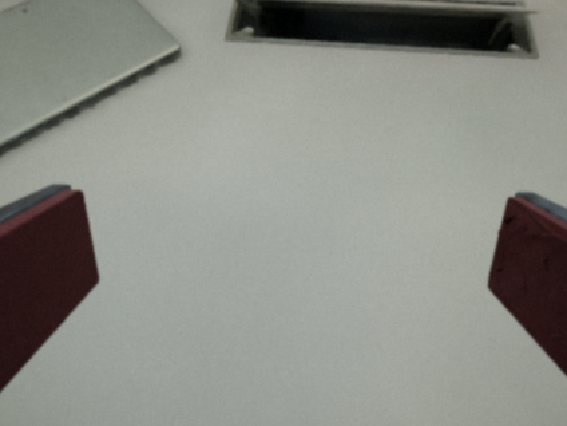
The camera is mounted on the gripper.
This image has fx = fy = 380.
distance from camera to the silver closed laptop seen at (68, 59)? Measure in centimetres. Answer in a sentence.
Measured from the camera, the silver closed laptop seen at (68, 59) is 57.8 centimeters away.

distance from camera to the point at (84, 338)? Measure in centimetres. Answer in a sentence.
Measured from the camera, the point at (84, 338) is 42.0 centimeters away.

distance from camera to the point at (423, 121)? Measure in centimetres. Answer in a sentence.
Measured from the camera, the point at (423, 121) is 54.7 centimeters away.

